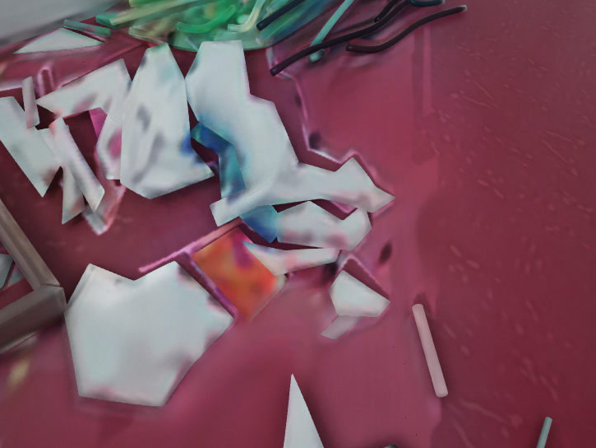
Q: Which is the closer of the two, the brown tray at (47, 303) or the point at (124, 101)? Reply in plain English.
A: The brown tray at (47, 303) is closer.
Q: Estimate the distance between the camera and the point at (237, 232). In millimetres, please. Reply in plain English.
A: Approximately 398 mm.
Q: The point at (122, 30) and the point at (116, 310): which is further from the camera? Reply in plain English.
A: The farther one is the point at (122, 30).
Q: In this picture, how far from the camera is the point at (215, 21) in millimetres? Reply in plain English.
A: Maybe 513 mm.
